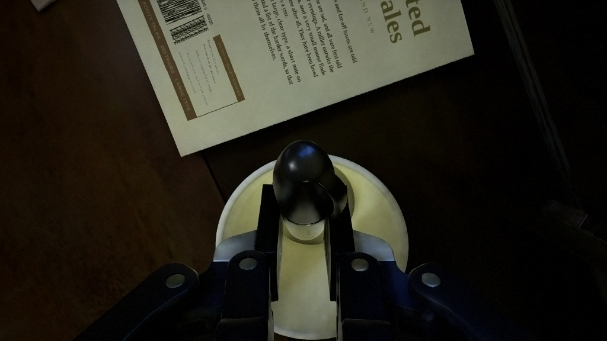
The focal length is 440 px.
Depth estimate for the spot at pixel <201, 115>, please. I need it in meters. Leave out the unit.
Answer: 0.282
Calculate the distance from the spot at pixel <598, 76> to the spot at pixel <341, 264>. I need it in meters. Leave out the unit.
Answer: 0.231
What's the range from the camera to the spot at pixel <361, 334> (meters)? Leave out the unit.
Answer: 0.099
